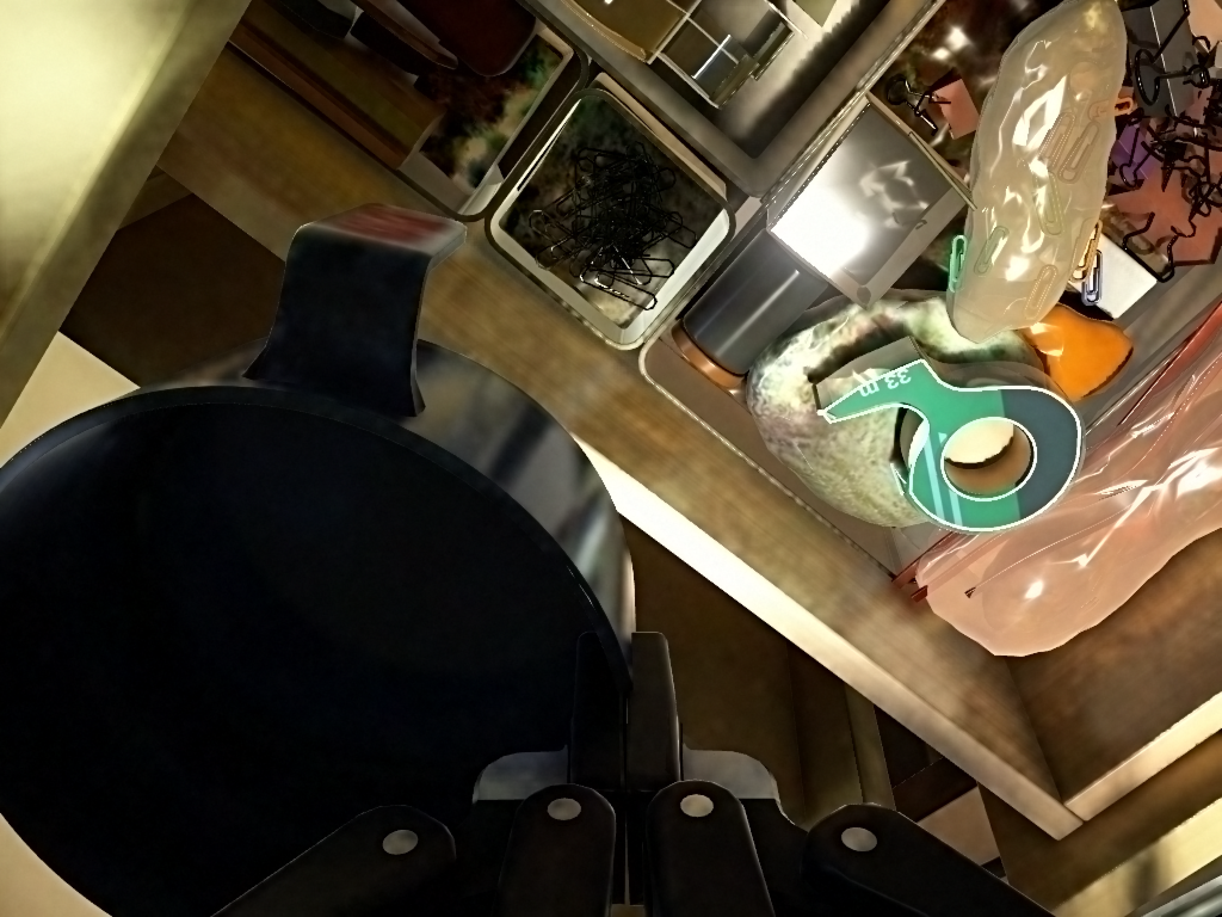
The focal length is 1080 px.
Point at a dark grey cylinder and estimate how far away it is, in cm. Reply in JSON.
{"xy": [726, 338], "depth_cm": 40.1}
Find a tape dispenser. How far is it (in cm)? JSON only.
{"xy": [1029, 445], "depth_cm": 37.5}
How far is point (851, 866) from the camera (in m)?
0.12
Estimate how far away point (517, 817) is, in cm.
12.6
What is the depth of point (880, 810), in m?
0.13
